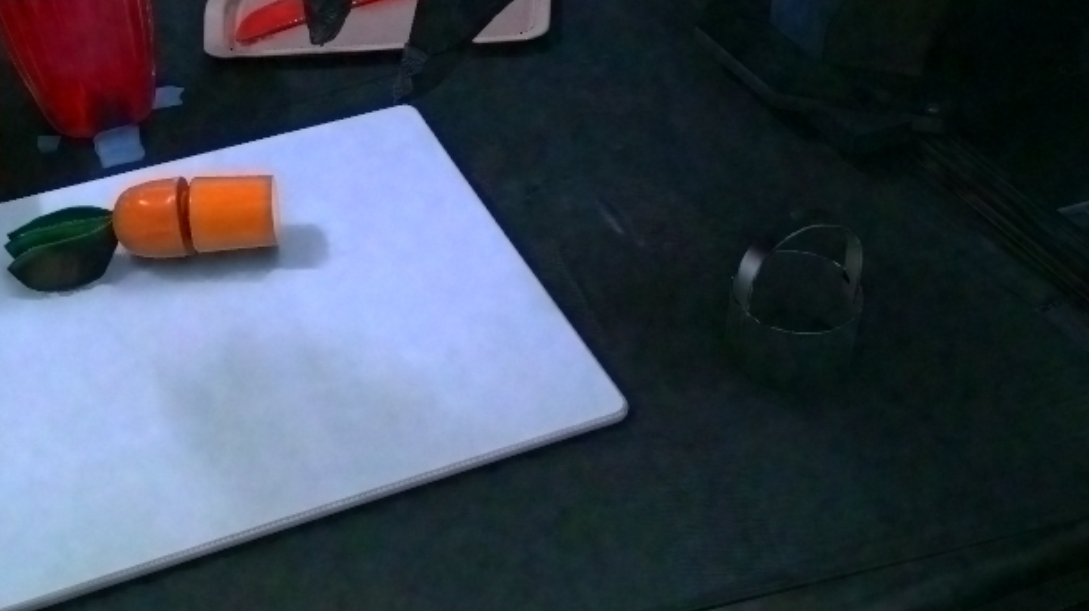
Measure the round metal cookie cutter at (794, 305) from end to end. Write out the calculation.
Physical size ≈ 8.1 cm
Endpoints: (785, 392), (806, 209)
Size in pixels = sqrt((806 - 785)^2 + (392 - 209)^2) = 184 px
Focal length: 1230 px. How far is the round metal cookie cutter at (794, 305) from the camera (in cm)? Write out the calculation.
Distance from the camera = focal length * physical size / size in pixels = 1230 * 8.1 / 184 = 54.1 cm
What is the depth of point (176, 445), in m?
0.519
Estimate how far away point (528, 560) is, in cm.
47.1
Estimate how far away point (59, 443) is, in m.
0.524
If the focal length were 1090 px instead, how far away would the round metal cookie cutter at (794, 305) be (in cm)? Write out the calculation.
Distance from the camera = focal length * physical size / size in pixels = 1090 * 8.1 / 184 = 48.0 cm
